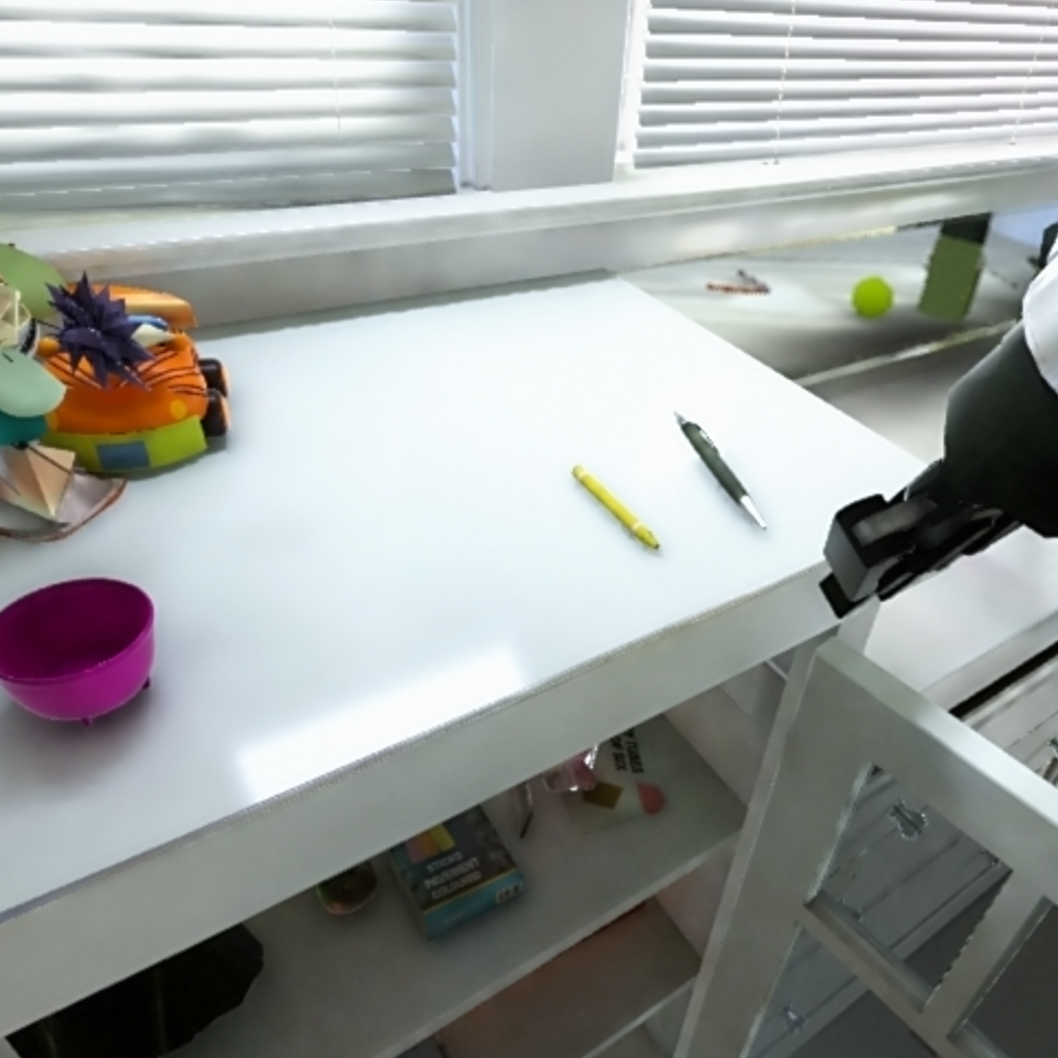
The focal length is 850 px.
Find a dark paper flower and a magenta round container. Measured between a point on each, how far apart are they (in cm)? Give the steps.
Dark paper flower: pixel (97, 317), depth ~ 39.0 cm
Magenta round container: pixel (77, 628), depth ~ 36.2 cm
Gap across the image ~ 14.0 cm
Depth gap = 39.0 - 36.2 = 2.8 cm
Total distance = sqrt(gap across the image**2 + depth gap**2) = sqrt(14.0**2 + 2.8**2) = 14.3 cm
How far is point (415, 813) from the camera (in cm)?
37.6
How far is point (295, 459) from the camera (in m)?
0.51
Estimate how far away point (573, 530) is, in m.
0.48
